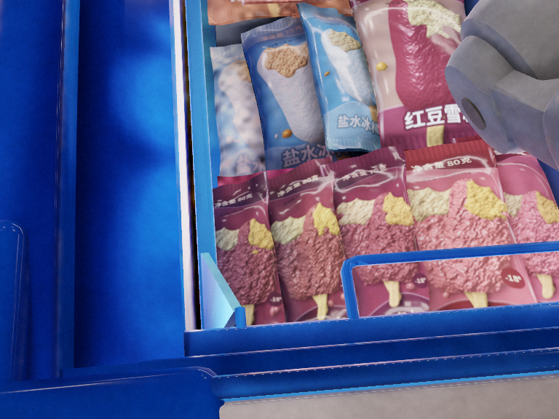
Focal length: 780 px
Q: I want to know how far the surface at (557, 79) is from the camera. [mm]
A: 329 mm
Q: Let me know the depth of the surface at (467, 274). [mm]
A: 551 mm
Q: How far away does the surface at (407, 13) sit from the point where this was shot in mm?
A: 732 mm
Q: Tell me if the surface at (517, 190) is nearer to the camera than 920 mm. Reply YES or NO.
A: YES
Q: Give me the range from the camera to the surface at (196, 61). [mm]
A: 585 mm
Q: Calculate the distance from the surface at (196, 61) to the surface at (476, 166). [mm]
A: 228 mm
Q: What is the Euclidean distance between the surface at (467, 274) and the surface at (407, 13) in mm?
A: 292 mm
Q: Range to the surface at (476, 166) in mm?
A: 603 mm
